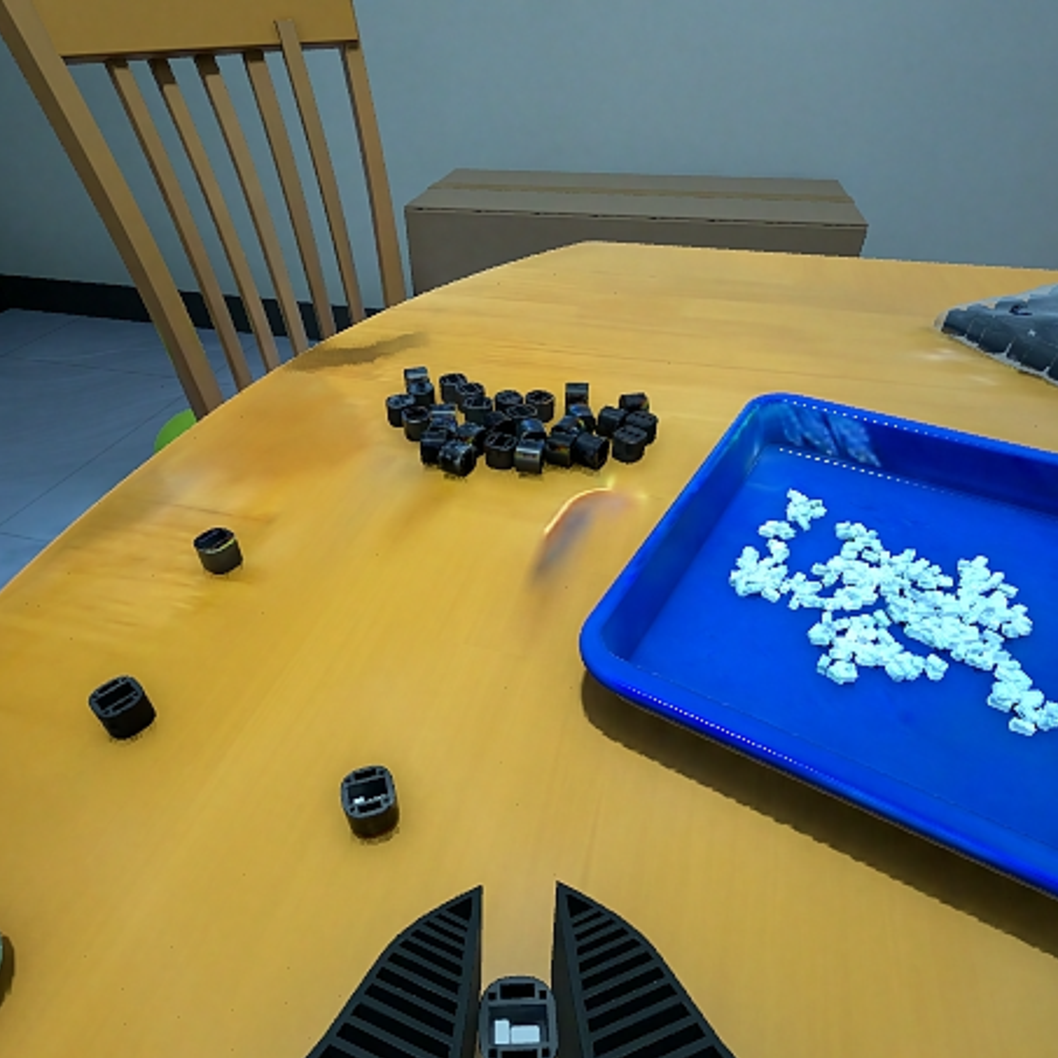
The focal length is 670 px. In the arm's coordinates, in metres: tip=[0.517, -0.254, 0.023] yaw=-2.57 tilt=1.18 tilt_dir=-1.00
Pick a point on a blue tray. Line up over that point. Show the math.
Blue tray: at (947, 762)
Spot straight below the gripper: (519, 1016)
Gap right in the picture ≈ 0.131 m
Gap up in the picture ≈ 0.065 m
Picture right, in the arm's axes = (cos(yaw), sin(yaw)) = (cos(-2.57), sin(-2.57)) = (-0.841, -0.541)
Picture up, in the arm's axes = (-sin(yaw), cos(yaw)) = (0.541, -0.841)
Move = gap right × picture right + gap up × picture up = 0.131 × (-0.841, -0.541) + 0.065 × (0.541, -0.841) = (-0.075, -0.126) m
New position = tip + move = (0.517, -0.254) + (-0.075, -0.126) = (0.442, -0.380) m
Distance to move = √((-0.075)² + (-0.126)²) = 0.147 m
Already lined up (within 0.02 m)? 0.147 ≥ 0.02, so no
